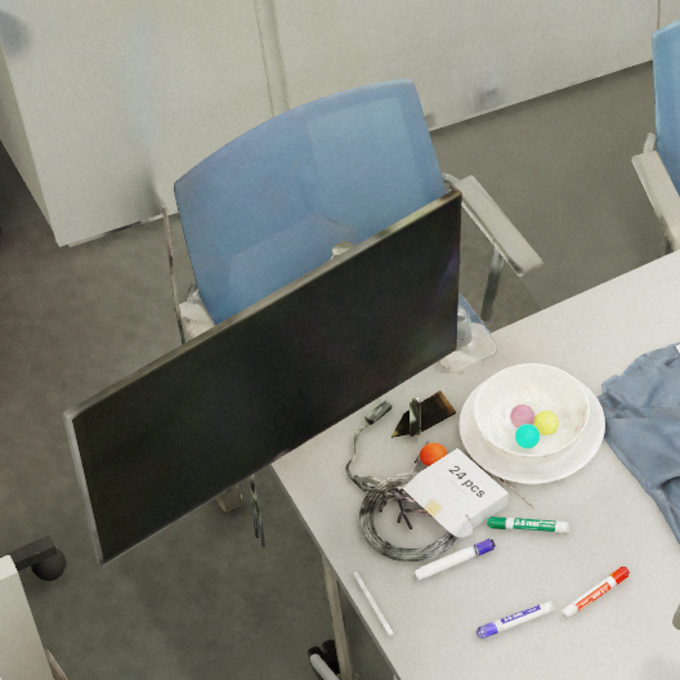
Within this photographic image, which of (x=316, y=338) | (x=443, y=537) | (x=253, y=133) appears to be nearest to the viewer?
(x=316, y=338)

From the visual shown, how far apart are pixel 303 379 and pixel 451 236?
296 millimetres

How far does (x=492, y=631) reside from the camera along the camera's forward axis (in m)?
3.367

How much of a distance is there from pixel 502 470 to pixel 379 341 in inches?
13.16

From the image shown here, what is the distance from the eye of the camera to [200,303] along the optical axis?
392.1 cm

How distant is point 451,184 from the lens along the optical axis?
13.293ft

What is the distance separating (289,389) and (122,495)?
0.940ft

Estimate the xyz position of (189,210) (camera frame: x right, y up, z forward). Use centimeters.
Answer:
(-25.3, 21.8, 385.9)

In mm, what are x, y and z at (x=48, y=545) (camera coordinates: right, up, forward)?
(-551, -388, 4317)

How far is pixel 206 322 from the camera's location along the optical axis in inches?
153.45

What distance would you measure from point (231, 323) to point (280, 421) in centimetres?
28.8

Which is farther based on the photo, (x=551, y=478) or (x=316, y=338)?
(x=551, y=478)

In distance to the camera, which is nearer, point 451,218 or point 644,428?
point 451,218

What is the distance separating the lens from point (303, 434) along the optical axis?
3.404 meters

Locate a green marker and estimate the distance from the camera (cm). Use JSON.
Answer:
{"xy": [522, 523], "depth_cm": 348.0}

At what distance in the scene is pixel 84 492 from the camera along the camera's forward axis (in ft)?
10.329

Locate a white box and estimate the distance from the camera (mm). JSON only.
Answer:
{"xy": [474, 492], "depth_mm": 3504}

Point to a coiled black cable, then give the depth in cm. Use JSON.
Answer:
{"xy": [367, 519], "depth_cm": 351.5}

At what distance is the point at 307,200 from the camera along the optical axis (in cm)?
397.4

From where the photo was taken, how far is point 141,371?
305.0 centimetres

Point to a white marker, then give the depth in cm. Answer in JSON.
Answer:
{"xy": [457, 557], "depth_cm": 345.0}

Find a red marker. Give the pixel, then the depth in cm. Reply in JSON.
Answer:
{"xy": [591, 595], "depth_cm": 339.0}
